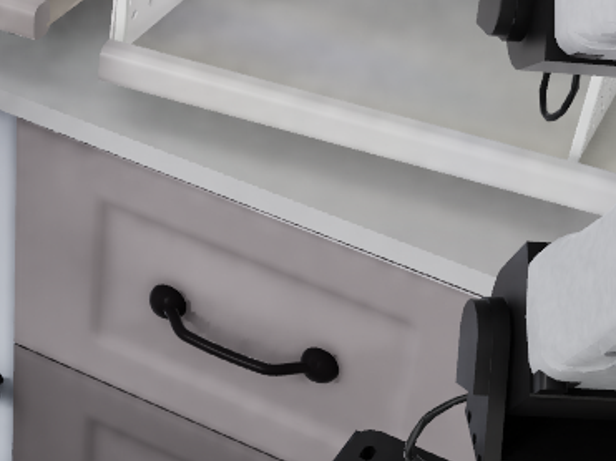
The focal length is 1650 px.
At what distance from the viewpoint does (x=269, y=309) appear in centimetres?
111.4

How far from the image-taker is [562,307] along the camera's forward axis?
0.609 m

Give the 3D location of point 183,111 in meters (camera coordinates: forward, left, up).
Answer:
(1.123, 0.085, 0.081)

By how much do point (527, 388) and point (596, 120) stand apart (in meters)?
0.495

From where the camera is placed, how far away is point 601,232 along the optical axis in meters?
0.581

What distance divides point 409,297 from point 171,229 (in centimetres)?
17.7

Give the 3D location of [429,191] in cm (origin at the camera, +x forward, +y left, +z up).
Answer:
(108.0, -7.9, 2.5)

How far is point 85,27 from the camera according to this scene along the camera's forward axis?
3.947ft

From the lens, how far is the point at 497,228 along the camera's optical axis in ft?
3.460

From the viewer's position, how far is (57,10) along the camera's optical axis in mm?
1126

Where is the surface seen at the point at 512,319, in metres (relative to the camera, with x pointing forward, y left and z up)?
(0.662, -0.082, -0.036)

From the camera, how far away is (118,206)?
44.54 inches

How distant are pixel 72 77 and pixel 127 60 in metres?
0.085

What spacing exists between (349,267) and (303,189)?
5.9 cm

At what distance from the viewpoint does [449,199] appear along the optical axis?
1075 millimetres

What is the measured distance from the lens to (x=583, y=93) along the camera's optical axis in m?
1.159
